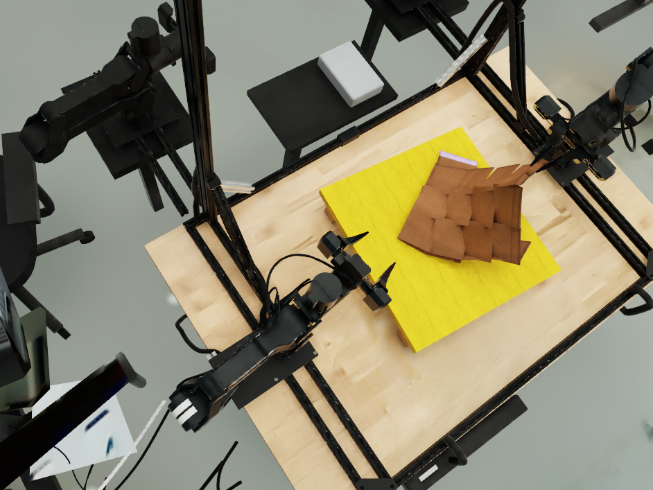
Q: Is the shirt seen at (451, 231) further back in the scene than the box seen at (341, 69)?
A: no
Q: Is the spot at pixel (637, 234) further back in the scene than the spot at pixel (462, 180)?
A: yes
Q: Is the spot at pixel (622, 199) further back in the scene than the spot at pixel (464, 184)?
A: yes
Q: Compute the depth of the spot at pixel (350, 190) in camera coordinates. Round it. Reply in plain English.
A: Seen from the camera, the spot at pixel (350, 190) lies at a depth of 4 ft.
Q: How far from the box seen at (341, 69) is the shirt seen at (451, 231)? Round it. Reply in plain English.
A: The shirt seen at (451, 231) and the box seen at (341, 69) are 2 ft apart.
Q: distance camera the spot at pixel (595, 316)
Round it. Reply in plain English.
A: Looking through the camera, the spot at pixel (595, 316) is about 4 ft away.
Q: Depth estimate for the spot at pixel (253, 317), please. Round it. Reply in plain English.
A: The spot at pixel (253, 317) appears at a camera distance of 4 ft.
